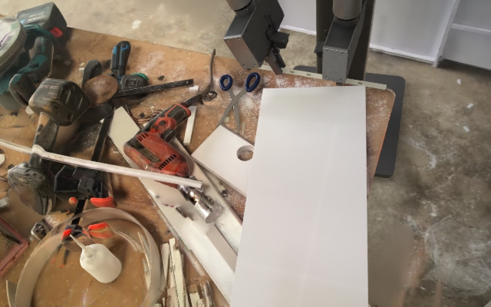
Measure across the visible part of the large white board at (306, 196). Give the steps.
Physical size ≈ 19.7 cm
Opposite edges: (247, 196), (366, 196)
Apparent size = 366 - 247 = 119 px
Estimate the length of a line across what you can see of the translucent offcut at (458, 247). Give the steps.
Physical size ≈ 24.3 cm
Opposite edges: (458, 221), (458, 290)
Apparent size = 290 - 221 = 69 px
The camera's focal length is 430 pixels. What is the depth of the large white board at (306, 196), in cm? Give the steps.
Distance from the camera = focal length × physical size / apparent size = 430 × 19.7 / 119 = 71.2 cm
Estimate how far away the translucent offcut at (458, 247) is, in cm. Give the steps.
Distance from the camera = focal length × physical size / apparent size = 430 × 24.3 / 69 = 151.4 cm
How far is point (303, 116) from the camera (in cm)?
79.3
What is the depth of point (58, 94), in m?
0.830
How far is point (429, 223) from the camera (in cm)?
151.2
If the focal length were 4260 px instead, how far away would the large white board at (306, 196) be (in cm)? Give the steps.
Distance from the camera = focal length × physical size / apparent size = 4260 × 19.7 / 119 = 705.2 cm
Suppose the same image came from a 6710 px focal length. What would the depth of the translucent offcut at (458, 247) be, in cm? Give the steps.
Distance from the camera = focal length × physical size / apparent size = 6710 × 24.3 / 69 = 2363.1 cm
